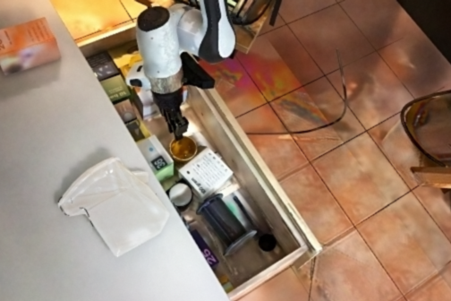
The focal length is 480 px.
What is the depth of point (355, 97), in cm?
240.5
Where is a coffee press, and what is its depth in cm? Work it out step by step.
Location: (233, 226)
Edge pixels: (207, 199), (242, 246)
Apparent size = sqrt((242 - 207)**2 + (246 - 199)**2) = 59 px
True size ~ 14.8 cm
Distance from the camera = focal length * true size / apparent size = 480 * 14.8 / 59 = 120.4 cm
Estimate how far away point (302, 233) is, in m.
1.140
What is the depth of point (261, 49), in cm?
242.2
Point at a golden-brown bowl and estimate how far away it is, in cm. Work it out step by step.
Location: (179, 145)
Edge pixels: (171, 154), (195, 142)
Apparent size = sqrt((195 - 171)**2 + (154 - 142)**2) = 27 px
True size ~ 6.9 cm
Distance from the camera = focal length * true size / apparent size = 480 * 6.9 / 27 = 122.7 cm
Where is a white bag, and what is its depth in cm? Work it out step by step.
Location: (122, 219)
Edge pixels: (83, 173), (157, 235)
Apparent size = sqrt((157 - 83)**2 + (235 - 173)**2) = 97 px
True size ~ 20.1 cm
Distance from the camera = focal length * true size / apparent size = 480 * 20.1 / 97 = 99.5 cm
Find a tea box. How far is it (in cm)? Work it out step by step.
Location: (18, 56)
Edge pixels: (17, 25), (30, 68)
Apparent size = sqrt((30 - 17)**2 + (68 - 25)**2) = 45 px
True size ~ 9.7 cm
Distance from the camera = focal length * true size / apparent size = 480 * 9.7 / 45 = 103.5 cm
